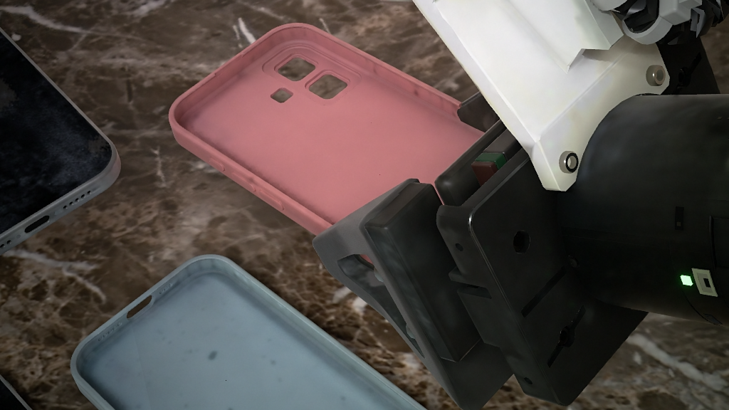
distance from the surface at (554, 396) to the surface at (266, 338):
5.7 inches
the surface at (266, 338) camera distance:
14.7 inches
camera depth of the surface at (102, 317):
15.3 inches
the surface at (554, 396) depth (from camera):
10.2 inches
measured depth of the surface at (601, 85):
10.0 inches
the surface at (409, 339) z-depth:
11.6 inches
